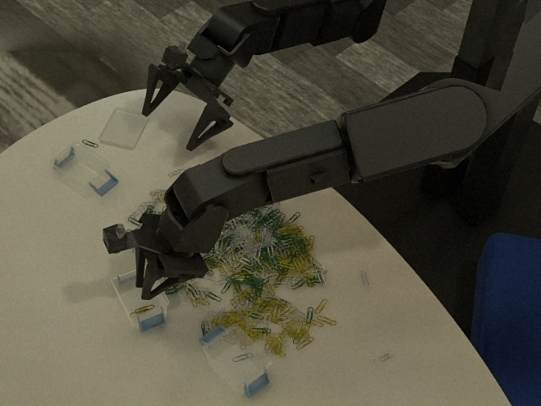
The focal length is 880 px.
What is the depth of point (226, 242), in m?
1.32
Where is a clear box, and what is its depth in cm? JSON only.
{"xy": [142, 320], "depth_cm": 121.5}
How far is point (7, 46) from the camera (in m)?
2.46
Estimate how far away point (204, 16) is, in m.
2.54
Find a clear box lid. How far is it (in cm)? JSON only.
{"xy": [128, 135], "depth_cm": 144.3}
